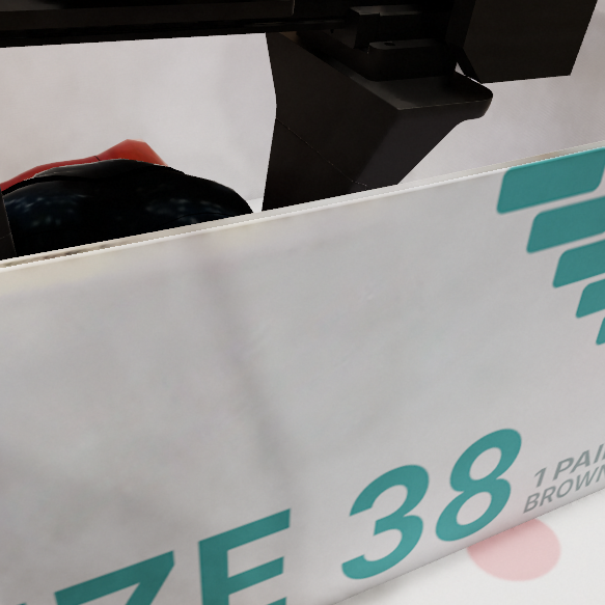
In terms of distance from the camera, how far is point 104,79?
314mm

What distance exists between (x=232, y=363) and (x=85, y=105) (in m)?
0.226

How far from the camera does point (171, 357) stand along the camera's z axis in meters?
0.120

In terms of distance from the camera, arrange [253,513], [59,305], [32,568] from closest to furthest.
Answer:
[59,305] < [32,568] < [253,513]

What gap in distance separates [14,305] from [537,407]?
132 millimetres

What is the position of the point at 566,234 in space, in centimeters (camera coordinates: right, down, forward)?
(5.3, -1.4, 15.7)

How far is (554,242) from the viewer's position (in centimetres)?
15.6

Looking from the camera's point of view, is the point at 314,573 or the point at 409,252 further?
the point at 314,573

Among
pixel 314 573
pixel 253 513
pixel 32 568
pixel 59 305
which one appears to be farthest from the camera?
pixel 314 573

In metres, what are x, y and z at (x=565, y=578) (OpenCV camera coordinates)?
(0.069, 0.073, 0.202)

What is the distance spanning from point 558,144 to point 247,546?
228mm

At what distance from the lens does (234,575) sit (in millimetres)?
160

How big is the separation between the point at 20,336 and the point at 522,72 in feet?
0.392

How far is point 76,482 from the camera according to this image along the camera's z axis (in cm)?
12.4

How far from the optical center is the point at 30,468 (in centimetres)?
11.8

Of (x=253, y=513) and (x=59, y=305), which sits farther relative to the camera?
(x=253, y=513)

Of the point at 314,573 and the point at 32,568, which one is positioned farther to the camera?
the point at 314,573

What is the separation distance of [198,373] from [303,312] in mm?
21

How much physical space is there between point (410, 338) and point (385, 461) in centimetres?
3.3

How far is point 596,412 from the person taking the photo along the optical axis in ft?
0.669

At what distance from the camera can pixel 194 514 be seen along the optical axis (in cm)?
14.3

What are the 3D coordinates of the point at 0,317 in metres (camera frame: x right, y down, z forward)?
(-0.043, 0.002, 0.102)

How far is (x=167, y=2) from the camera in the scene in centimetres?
13.1
